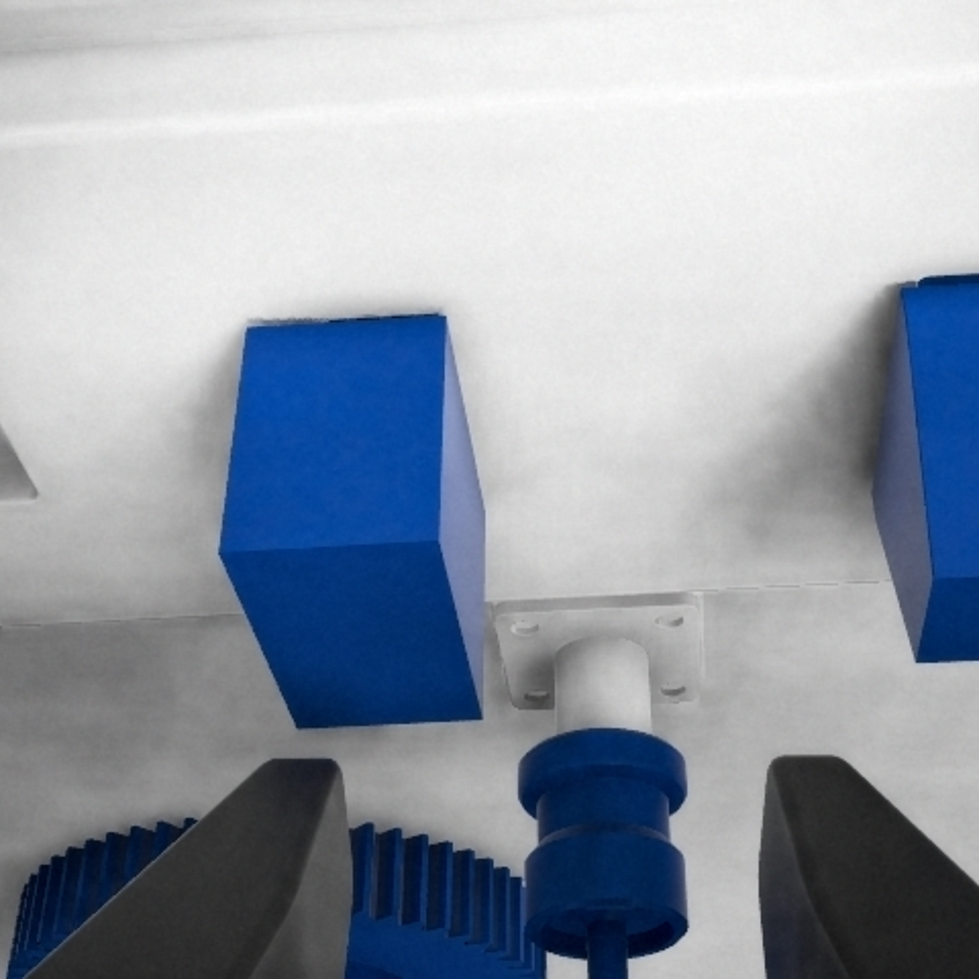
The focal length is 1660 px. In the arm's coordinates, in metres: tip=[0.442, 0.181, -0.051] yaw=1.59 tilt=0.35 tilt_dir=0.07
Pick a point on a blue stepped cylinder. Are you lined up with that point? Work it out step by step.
Blue stepped cylinder: pixel (627, 884)
Going straight down, the gripper lands at: (551, 422)
Offset right in the image ≈ 0.005 m
Offset up in the image ≈ -0.036 m
Image right, in the arm's axes = (cos(yaw), sin(yaw)) = (cos(1.59), sin(1.59)) = (-0.019, 1.000)
Image up, in the arm's axes = (-sin(yaw), cos(yaw)) = (-1.000, -0.019)
Move = offset right × image right + offset up × image up = 0.005 × (-0.019, 1.000) + (-0.036) × (-1.000, -0.019) = (0.036, 0.006) m
Goal = tip + move = (0.442, 0.181) + (0.036, 0.006) = (0.478, 0.187) m
Length of the move = √(0.036² + 0.006²) = 0.036 m
Lined up (within 0.02 m)? 0.036 ≥ 0.02, so no
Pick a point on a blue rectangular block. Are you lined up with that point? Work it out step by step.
Blue rectangular block: pixel (965, 415)
Going straight down, the gripper lands at: (551, 422)
Offset right in the image ≈ 0.024 m
Offset up in the image ≈ 0.012 m
Image right, in the arm's axes = (cos(yaw), sin(yaw)) = (cos(1.59), sin(1.59)) = (-0.019, 1.000)
Image up, in the arm's axes = (-sin(yaw), cos(yaw)) = (-1.000, -0.019)
Move = offset right × image right + offset up × image up = 0.024 × (-0.019, 1.000) + 0.012 × (-1.000, -0.019) = (-0.012, 0.024) m
Goal = tip + move = (0.442, 0.181) + (-0.012, 0.024) = (0.430, 0.205) m
Length of the move = √((-0.012)² + 0.024²) = 0.027 m
Lined up (within 0.02 m)? 0.027 ≥ 0.02, so no
